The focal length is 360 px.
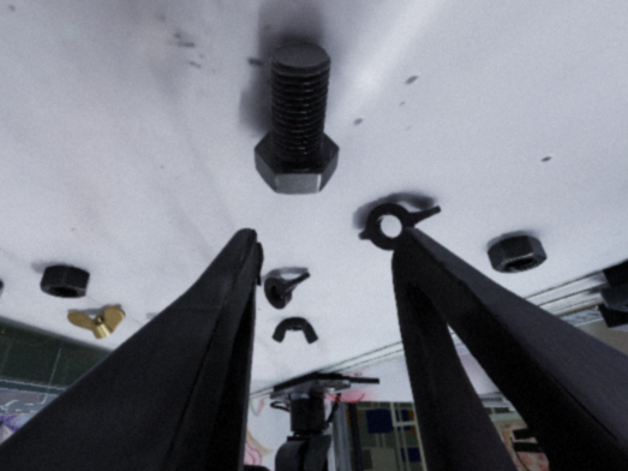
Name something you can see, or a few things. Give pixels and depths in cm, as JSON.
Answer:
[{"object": "black hex nut", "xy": [67, 284], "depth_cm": 19.5}, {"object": "black screw", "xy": [305, 143], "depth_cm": 10.3}, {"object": "black wing nut", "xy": [389, 244], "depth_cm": 16.1}]

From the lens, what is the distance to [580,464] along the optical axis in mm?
42

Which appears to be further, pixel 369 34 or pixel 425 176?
pixel 425 176

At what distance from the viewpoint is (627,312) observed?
0.896ft

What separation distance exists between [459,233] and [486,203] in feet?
0.092

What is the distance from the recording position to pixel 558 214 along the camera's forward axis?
0.604 feet

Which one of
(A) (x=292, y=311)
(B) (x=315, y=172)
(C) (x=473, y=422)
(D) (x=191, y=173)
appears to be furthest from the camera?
(A) (x=292, y=311)

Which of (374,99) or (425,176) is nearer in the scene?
(374,99)

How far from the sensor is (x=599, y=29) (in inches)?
3.89

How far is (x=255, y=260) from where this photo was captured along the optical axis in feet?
0.302

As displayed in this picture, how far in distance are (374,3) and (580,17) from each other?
0.054 metres

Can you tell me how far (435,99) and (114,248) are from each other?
170mm

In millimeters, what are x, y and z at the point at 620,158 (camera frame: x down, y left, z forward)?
(-31, -119, 148)

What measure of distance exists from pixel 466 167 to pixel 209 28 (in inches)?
4.25

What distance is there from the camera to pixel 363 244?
0.654ft

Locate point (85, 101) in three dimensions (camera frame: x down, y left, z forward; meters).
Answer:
(-0.041, 0.071, 0.104)

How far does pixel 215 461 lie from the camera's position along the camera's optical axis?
0.239ft

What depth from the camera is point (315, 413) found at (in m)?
0.619
